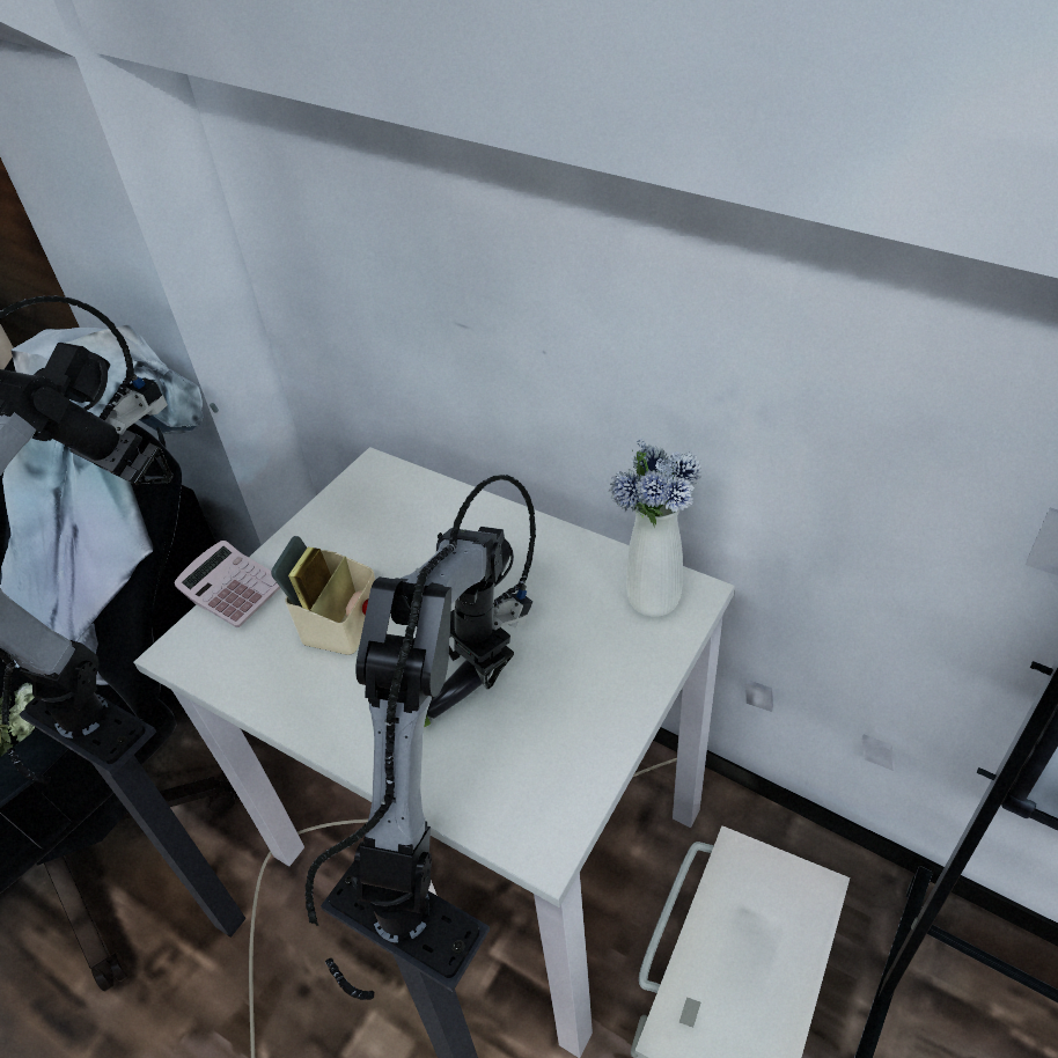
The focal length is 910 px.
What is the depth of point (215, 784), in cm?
208.4
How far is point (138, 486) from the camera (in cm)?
167.5
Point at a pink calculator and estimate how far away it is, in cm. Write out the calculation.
Position in the image: (215, 590)
Edge pixels: (205, 609), (249, 558)
Apparent size = √((249 - 205)² + (609 - 558)²) = 67 px
True size ≈ 12.0 cm
Distance = focal length · true size / apparent size = 910 · 12.0 / 67 = 163.0 cm
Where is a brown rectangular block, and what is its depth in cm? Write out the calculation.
Position in the image: (309, 578)
Edge pixels: (297, 596), (322, 555)
Apparent size = √((322 - 297)² + (596 - 555)²) = 48 px
True size ≈ 7.5 cm
Distance = focal length · true size / apparent size = 910 · 7.5 / 48 = 142.2 cm
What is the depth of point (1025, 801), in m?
1.184
